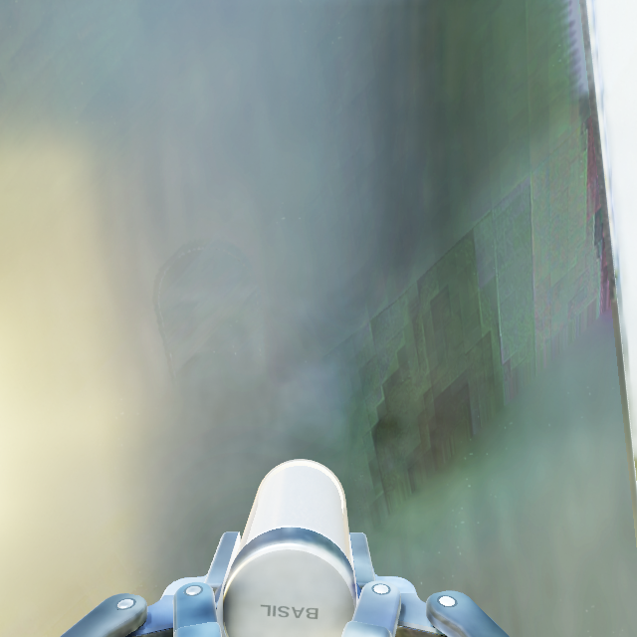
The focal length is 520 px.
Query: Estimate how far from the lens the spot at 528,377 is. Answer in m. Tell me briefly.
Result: The distance between the lens and the spot at 528,377 is 0.294 m.
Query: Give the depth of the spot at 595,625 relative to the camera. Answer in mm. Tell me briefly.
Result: The spot at 595,625 has a depth from the camera of 302 mm.
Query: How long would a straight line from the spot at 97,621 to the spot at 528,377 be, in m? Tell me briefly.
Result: The estimated distance from the spot at 528,377 to the spot at 97,621 is 0.241 m.
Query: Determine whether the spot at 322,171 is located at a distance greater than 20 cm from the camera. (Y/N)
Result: Y
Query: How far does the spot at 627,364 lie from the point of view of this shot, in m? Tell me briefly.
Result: Seen from the camera, the spot at 627,364 lies at a depth of 0.296 m.
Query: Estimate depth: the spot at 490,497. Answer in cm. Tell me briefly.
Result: The spot at 490,497 is at a depth of 29.9 cm.
